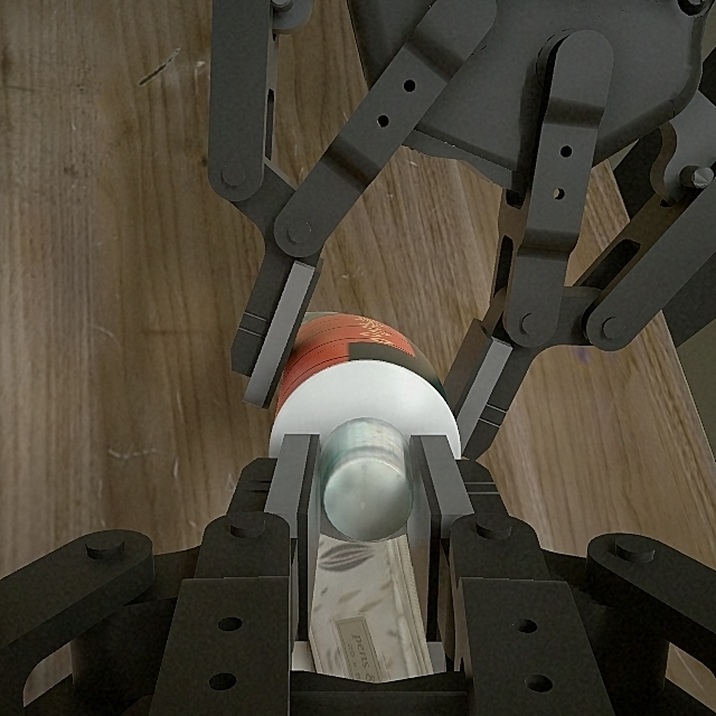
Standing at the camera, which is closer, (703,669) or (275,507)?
(275,507)

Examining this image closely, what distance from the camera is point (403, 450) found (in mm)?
149

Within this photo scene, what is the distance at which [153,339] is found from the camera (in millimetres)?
360

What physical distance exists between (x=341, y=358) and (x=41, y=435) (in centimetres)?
21.0

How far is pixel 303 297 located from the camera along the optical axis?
18.5cm

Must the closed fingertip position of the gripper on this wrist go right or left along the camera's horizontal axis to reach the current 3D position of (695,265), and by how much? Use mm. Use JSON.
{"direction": "right", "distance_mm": 76}

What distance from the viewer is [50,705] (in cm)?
10.5

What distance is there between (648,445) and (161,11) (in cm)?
36.0

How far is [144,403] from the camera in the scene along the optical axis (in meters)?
0.345

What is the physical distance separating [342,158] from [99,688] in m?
0.114

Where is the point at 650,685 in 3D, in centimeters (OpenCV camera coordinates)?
(3.9, 4.3, 10.6)

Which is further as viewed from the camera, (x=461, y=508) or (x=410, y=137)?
(x=410, y=137)

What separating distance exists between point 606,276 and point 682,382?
0.259m

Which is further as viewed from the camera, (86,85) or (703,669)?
(86,85)

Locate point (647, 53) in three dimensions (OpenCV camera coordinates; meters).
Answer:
(0.062, -0.066, 0.171)

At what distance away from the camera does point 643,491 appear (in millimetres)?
394

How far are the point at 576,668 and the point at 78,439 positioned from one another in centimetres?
29.0

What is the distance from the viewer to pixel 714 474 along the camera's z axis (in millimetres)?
410

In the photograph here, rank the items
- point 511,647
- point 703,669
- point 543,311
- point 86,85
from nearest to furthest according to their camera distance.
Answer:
point 511,647
point 543,311
point 703,669
point 86,85

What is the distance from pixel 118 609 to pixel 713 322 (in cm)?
176.3

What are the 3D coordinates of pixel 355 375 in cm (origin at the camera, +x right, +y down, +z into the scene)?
(-0.1, 0.3, 15.8)

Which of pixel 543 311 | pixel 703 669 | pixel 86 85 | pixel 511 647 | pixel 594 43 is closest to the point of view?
pixel 511 647

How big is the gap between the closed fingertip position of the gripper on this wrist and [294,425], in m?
0.021

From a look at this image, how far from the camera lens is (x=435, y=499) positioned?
12.4cm

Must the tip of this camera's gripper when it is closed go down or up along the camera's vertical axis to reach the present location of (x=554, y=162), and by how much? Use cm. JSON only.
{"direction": "up", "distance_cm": 6.8}

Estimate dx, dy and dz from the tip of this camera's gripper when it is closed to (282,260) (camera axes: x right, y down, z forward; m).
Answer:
(-0.019, -0.049, 0.036)

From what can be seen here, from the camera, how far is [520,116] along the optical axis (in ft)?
0.573
